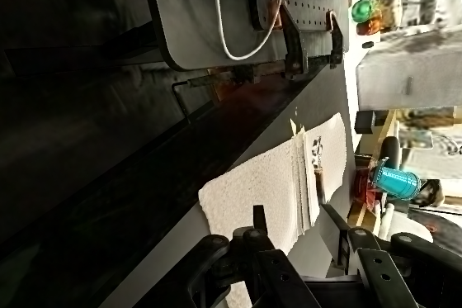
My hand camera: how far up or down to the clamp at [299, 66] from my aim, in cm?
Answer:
Up 13.3 centimetres.
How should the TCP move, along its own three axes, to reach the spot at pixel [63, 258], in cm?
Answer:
Left 24.5 centimetres, down 9.9 centimetres, forward 9.4 centimetres.
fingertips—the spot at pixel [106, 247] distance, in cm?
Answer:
22.4 centimetres.
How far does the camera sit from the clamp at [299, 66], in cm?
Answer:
35.2 centimetres.
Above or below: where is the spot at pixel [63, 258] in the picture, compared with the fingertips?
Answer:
Below.
